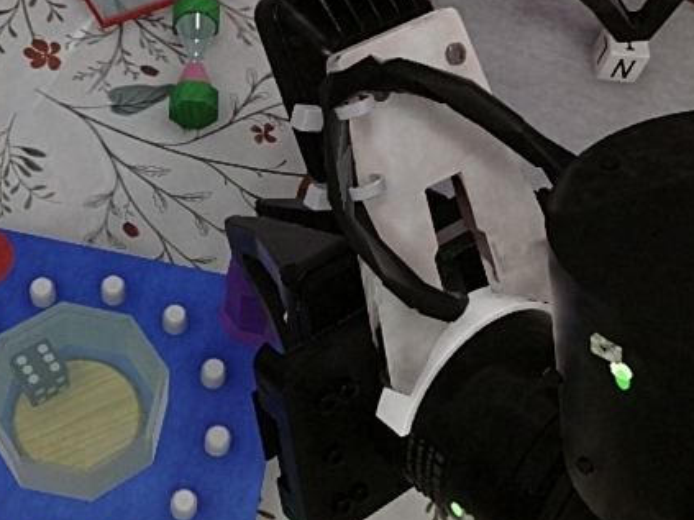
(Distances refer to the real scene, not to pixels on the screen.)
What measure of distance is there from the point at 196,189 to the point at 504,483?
0.27 meters

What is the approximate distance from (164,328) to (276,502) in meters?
0.08

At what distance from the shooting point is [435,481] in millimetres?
258

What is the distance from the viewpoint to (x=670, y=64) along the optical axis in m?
0.55

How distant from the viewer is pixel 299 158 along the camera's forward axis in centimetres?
49.4

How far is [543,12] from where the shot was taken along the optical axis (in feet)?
1.82

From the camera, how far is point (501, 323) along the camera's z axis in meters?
0.26

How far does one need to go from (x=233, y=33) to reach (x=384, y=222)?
0.30m

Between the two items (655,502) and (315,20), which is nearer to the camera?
(655,502)

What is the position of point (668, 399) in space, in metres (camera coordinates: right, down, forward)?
(0.049, 0.021, 0.167)

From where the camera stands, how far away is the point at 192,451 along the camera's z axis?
0.39m

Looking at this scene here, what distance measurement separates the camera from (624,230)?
17.4 cm

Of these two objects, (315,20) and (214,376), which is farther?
(214,376)

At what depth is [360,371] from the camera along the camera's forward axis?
0.871 feet

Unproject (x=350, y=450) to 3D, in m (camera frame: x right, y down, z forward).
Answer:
(0.001, 0.049, 0.277)

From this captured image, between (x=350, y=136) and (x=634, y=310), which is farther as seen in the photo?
(x=350, y=136)
